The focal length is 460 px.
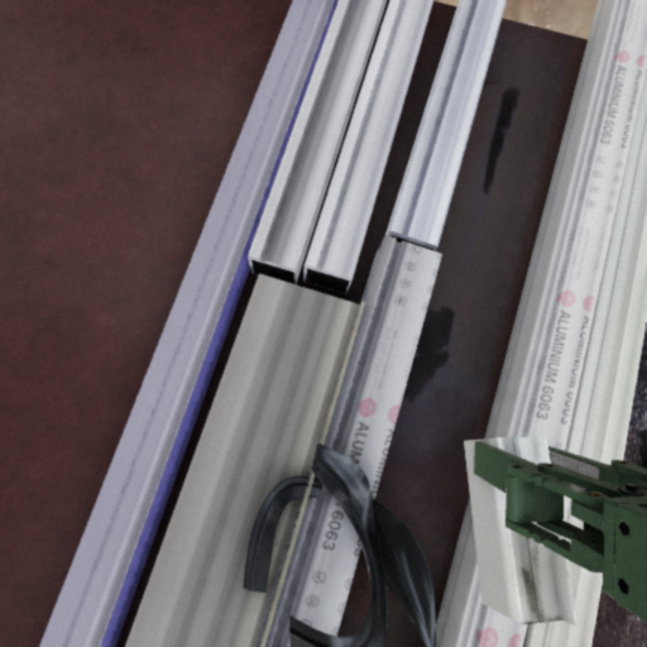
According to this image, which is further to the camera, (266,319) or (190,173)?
(190,173)

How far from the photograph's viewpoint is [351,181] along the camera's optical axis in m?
0.48

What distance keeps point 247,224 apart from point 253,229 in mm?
11

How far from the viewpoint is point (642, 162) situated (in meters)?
0.52

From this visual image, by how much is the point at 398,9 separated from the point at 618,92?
10.77 inches

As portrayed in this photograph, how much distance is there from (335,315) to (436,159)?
0.674 ft

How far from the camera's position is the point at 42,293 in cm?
48.5

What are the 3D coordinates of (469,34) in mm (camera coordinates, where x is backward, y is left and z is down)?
(-539, -170, -337)

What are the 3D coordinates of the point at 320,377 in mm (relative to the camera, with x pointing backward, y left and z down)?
(-435, 3, 51)

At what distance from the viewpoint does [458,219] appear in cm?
53.9

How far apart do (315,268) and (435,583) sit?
1.070 feet

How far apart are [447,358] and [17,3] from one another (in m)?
0.67

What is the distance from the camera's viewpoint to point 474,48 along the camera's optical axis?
1.755 ft

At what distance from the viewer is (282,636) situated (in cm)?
37.9

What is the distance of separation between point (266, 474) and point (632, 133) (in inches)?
21.42

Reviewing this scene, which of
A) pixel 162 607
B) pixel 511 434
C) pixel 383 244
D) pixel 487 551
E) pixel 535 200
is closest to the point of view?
pixel 487 551

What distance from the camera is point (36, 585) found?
0.42 metres

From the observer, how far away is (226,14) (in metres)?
0.59

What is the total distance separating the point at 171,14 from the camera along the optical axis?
22.84 inches

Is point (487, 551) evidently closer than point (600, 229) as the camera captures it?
Yes

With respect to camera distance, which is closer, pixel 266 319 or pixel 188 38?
pixel 266 319

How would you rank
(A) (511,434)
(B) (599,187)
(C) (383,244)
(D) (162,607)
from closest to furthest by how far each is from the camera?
(D) (162,607), (A) (511,434), (C) (383,244), (B) (599,187)

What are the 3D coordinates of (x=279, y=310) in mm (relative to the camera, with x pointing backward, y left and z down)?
(-448, 42, -13)
